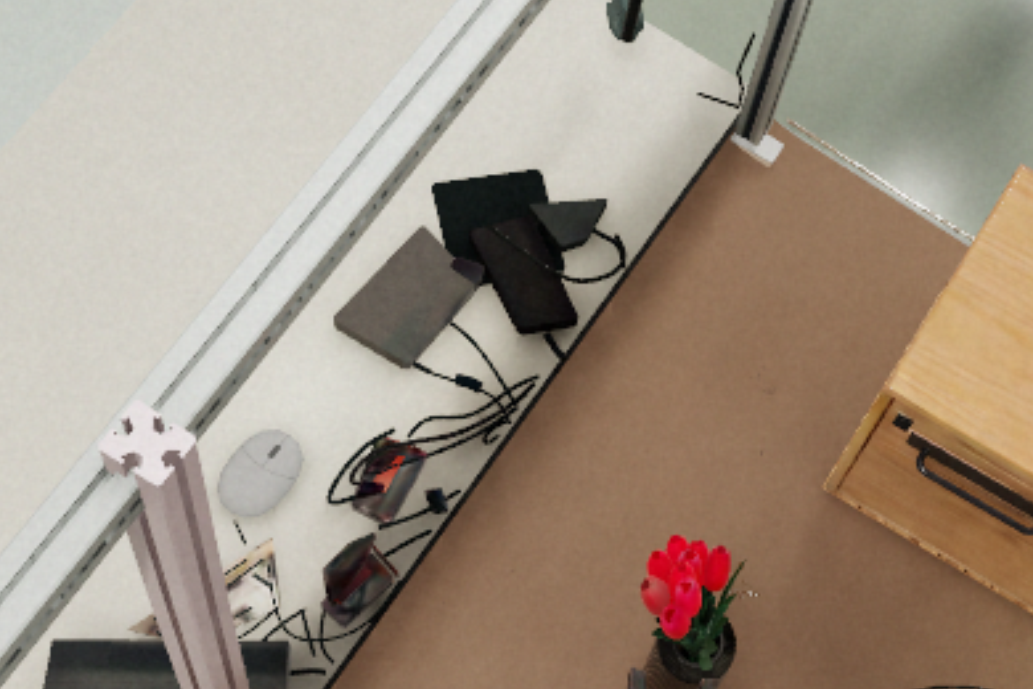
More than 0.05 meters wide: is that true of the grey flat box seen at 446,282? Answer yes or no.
Yes.
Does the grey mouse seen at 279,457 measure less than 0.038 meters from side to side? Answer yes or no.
No.
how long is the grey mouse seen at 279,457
0.12 meters.
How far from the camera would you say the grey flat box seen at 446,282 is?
2.53 meters.
